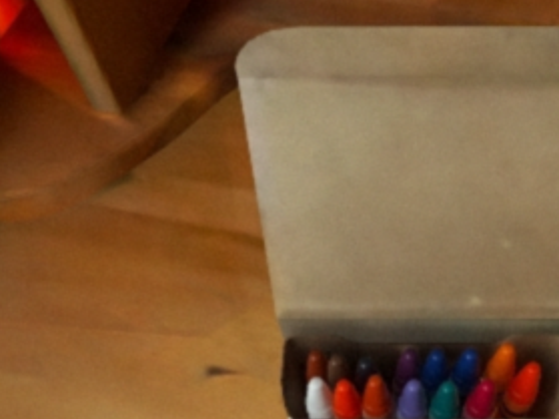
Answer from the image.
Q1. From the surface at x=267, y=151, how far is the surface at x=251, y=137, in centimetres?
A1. approximately 0.4 centimetres

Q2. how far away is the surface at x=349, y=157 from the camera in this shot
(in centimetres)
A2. approximately 13.9 centimetres

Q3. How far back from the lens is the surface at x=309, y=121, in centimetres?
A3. approximately 13.6 centimetres

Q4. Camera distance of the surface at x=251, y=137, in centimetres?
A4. approximately 14.0 centimetres

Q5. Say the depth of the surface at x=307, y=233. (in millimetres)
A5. approximately 151 millimetres

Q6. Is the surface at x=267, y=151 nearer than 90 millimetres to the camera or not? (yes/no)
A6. no

